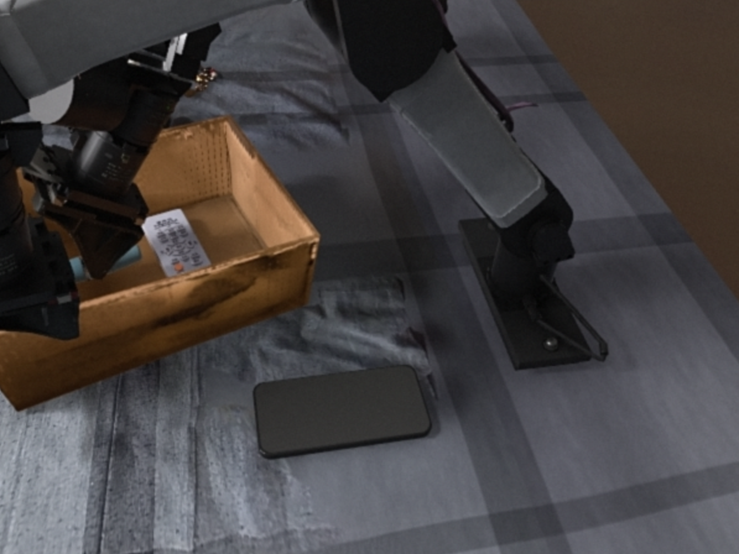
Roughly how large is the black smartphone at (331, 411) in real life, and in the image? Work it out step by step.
True size ≈ 15.4 cm
Endpoints: (255, 422), (424, 398)
Apparent size = sqrt((424 - 255)^2 + (422 - 398)^2) = 171 px
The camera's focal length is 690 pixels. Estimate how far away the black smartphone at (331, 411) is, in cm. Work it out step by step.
Distance = focal length * true size / apparent size = 690 * 15.4 / 171 = 62.1 cm
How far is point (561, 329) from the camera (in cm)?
67.8
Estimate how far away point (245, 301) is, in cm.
65.9
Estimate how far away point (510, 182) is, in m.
0.568
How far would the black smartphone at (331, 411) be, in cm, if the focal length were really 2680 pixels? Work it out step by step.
Distance = focal length * true size / apparent size = 2680 * 15.4 / 171 = 241.4 cm
